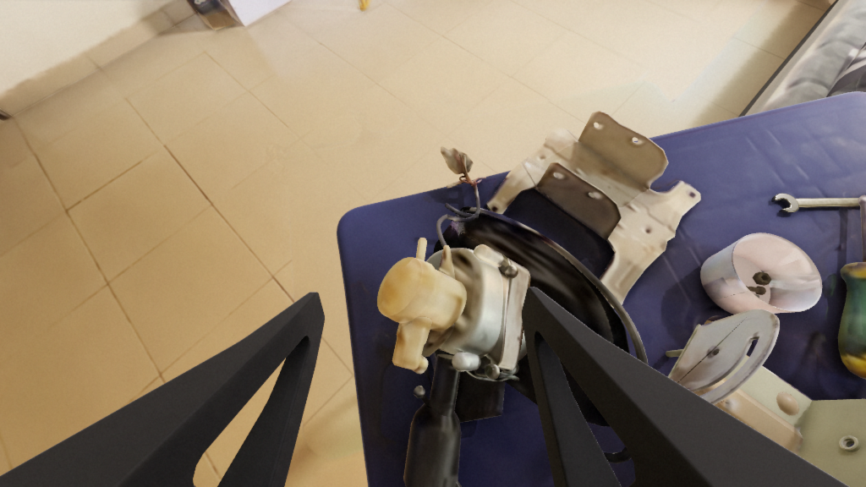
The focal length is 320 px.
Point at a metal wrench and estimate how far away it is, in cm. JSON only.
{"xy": [788, 202], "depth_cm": 31.8}
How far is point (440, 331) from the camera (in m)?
0.188
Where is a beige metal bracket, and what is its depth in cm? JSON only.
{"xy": [640, 217], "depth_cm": 30.6}
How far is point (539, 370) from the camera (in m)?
0.098
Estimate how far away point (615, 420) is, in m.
0.060
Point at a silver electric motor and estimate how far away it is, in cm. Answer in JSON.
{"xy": [468, 281], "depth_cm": 19.5}
